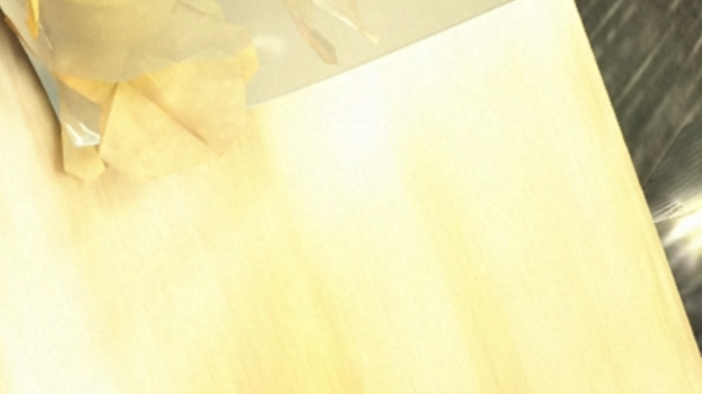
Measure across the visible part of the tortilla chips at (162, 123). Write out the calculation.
Real span ≈ 1.8 cm
Edges: (155, 72), (169, 174)
Span in pixels = √((169 − 155)² + (174 − 72)²) = 103 px
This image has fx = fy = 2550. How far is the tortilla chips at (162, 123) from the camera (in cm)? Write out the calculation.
Distance = focal length × real span / span in pixels = 2550 × 1.8 / 103 = 44.6 cm
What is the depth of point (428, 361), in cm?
54.0
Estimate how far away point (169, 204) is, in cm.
47.6
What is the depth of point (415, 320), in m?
0.541
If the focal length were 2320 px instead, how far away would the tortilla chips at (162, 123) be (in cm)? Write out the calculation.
Distance = focal length × real span / span in pixels = 2320 × 1.8 / 103 = 40.5 cm
